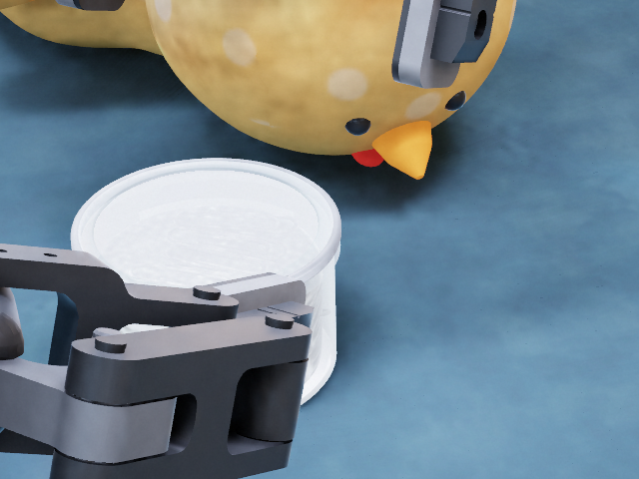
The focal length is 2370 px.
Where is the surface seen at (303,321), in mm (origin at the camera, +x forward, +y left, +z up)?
(448, 3, -16)

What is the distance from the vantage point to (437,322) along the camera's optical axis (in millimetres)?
559

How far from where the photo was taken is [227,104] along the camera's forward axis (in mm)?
591

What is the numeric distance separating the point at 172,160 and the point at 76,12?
0.171 ft

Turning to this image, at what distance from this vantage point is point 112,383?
1.195 feet

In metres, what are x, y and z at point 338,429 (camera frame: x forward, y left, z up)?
(0.524, -0.004, -0.042)

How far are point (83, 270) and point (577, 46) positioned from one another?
30.0 cm

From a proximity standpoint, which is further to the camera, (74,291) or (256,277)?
(256,277)

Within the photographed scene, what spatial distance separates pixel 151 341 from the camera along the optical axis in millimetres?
380

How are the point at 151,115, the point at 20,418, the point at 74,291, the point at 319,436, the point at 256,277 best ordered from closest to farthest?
the point at 20,418 < the point at 74,291 < the point at 256,277 < the point at 319,436 < the point at 151,115

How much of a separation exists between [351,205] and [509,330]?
0.225ft

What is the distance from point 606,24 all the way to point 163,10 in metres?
0.15

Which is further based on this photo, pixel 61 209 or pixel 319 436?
pixel 61 209

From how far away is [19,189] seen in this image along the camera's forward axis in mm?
616

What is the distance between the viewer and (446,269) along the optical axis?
579 millimetres

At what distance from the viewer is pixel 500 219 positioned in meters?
0.60

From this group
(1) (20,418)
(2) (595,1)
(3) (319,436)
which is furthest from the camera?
(2) (595,1)

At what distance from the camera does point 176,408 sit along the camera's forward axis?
38.5 centimetres

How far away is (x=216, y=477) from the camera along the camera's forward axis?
39.3cm

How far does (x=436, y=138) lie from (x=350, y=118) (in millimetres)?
58

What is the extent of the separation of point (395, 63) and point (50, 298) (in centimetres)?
12.2

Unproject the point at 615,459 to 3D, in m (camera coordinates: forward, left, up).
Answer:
(0.513, -0.064, -0.048)

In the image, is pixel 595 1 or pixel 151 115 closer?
pixel 151 115
